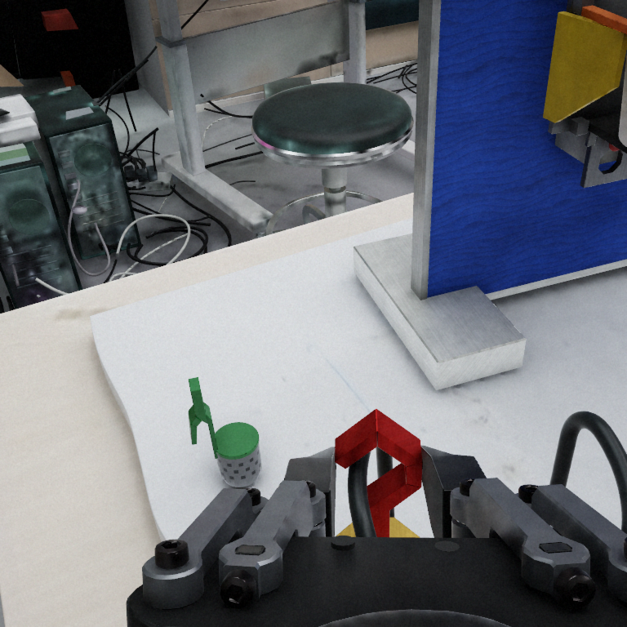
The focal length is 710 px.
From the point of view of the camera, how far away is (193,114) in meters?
1.887

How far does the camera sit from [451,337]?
439 millimetres

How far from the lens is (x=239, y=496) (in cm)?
14.8

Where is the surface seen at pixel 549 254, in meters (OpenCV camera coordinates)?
(0.162, -0.041, 0.486)

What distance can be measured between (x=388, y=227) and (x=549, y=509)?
474mm

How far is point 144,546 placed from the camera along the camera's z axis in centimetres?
38.2

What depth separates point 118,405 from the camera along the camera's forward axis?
18.58 inches

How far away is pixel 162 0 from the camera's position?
5.635 feet

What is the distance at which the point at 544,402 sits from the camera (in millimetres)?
424

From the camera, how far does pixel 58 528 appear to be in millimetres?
395

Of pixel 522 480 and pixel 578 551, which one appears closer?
pixel 578 551

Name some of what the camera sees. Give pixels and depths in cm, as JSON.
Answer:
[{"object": "infuser", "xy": [242, 437], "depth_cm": 37.7}, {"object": "red angular block", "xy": [394, 494], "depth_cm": 22.8}]

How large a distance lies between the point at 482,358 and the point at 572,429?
180mm

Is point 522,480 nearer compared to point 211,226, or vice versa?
point 522,480

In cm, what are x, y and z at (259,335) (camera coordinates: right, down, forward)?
(-3.8, 1.6, 49.4)

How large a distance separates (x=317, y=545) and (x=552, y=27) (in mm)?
349

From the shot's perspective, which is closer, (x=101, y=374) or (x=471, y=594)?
(x=471, y=594)

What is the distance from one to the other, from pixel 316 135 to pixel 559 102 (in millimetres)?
979
